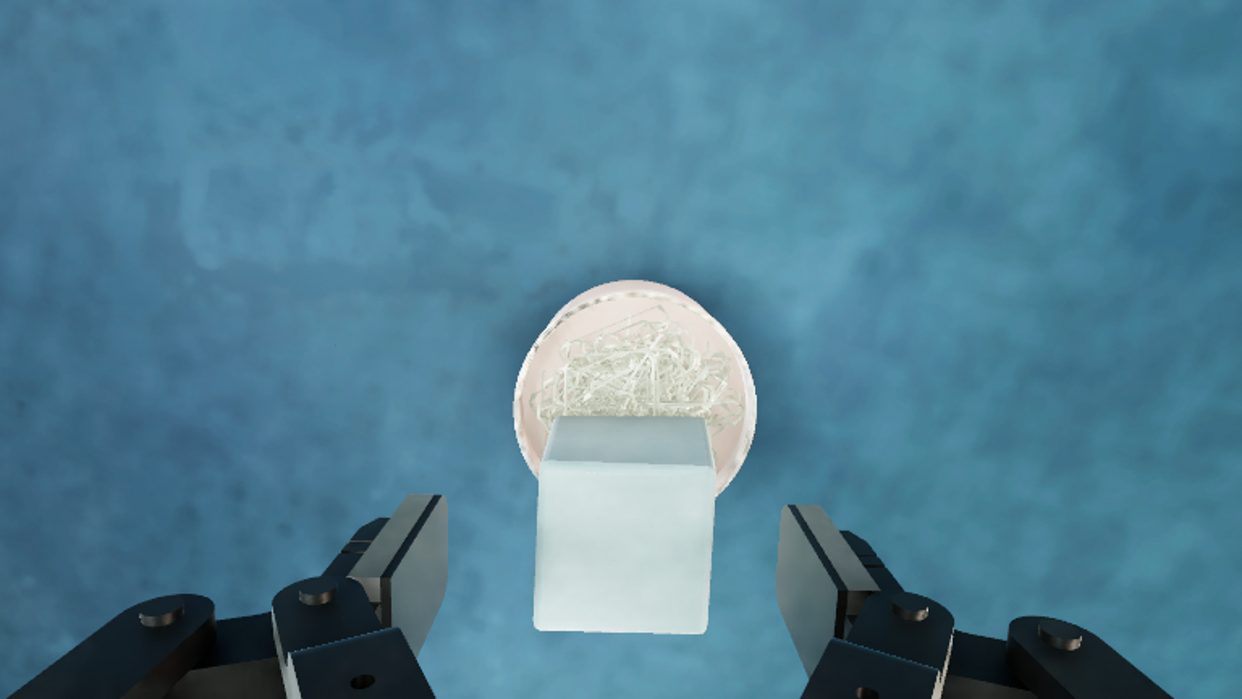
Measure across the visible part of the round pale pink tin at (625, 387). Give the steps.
Physical size ≈ 5.6 cm
Edge pixels: (524, 376), (750, 401)
Size in the image = √((750 - 524)² + (401 - 376)²) = 227 px
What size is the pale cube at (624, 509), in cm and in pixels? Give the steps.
Physical size ≈ 4.8 cm
Edge pixels: (622, 632), (627, 416)
Size in the image = √((627 - 622)² + (632 - 416)²) = 216 px
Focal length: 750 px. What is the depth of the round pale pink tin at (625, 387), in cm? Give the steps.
Distance from the camera = focal length × physical size / size in the image = 750 × 5.6 / 227 = 18.5 cm
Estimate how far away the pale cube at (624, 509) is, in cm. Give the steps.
Distance from the camera = focal length × physical size / size in the image = 750 × 4.8 / 216 = 16.7 cm
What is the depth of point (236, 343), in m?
0.220
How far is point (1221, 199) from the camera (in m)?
0.214
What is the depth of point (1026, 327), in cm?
22.1
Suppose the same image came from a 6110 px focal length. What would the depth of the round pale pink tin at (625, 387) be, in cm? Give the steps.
Distance from the camera = focal length × physical size / size in the image = 6110 × 5.6 / 227 = 150.7 cm
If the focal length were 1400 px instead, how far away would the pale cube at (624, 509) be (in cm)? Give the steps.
Distance from the camera = focal length × physical size / size in the image = 1400 × 4.8 / 216 = 31.1 cm
